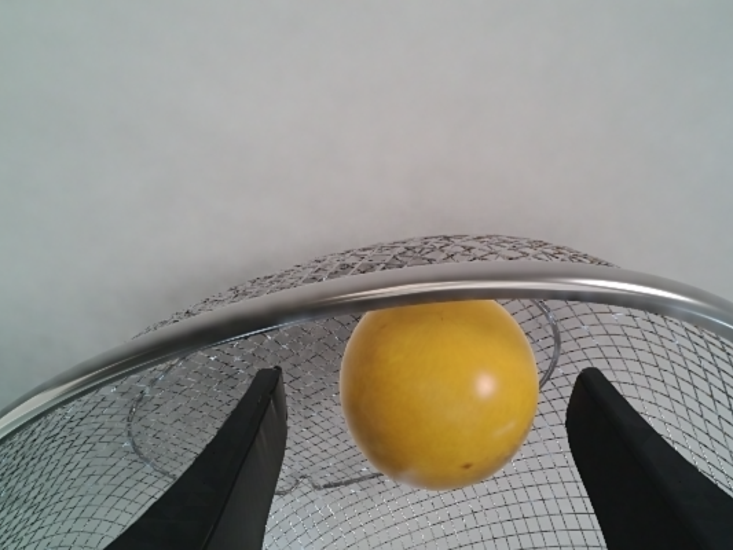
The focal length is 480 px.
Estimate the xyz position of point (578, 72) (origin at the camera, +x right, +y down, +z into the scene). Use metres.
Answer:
(0.055, -0.052, 0.123)

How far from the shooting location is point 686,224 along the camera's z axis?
0.508 ft

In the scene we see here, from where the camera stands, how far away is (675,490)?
9.4cm

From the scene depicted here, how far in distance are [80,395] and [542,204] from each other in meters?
0.133

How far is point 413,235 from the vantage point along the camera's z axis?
160mm

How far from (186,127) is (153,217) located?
1.42 inches

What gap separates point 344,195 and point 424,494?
0.221 metres

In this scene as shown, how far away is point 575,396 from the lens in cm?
13.2

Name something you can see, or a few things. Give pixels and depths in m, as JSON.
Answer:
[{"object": "yellow lemon", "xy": [472, 414], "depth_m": 0.114}]

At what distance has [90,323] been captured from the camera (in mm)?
193

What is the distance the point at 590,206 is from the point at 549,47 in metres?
0.054

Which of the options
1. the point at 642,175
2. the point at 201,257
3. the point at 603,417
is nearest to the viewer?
the point at 603,417

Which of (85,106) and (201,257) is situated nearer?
(85,106)

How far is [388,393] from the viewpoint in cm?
11.8

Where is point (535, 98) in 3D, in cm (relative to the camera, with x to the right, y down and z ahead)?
(4.5, -4.7, 12.8)

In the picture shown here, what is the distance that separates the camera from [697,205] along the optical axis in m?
0.150

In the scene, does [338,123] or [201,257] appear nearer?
[338,123]

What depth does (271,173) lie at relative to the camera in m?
0.146
